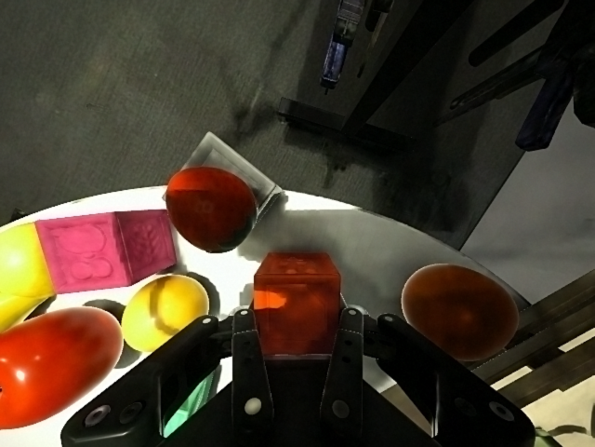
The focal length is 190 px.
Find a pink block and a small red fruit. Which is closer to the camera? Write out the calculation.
Pink block: at (87, 243), depth: about 12.9 cm
Small red fruit: at (214, 222), depth: about 8.5 cm
Depths: 8.5 < 12.9
Closer to the camera: small red fruit
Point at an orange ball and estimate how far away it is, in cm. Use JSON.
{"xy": [445, 318], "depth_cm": 12.8}
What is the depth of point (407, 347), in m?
0.09
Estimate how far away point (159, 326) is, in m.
0.14
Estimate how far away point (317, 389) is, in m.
0.07
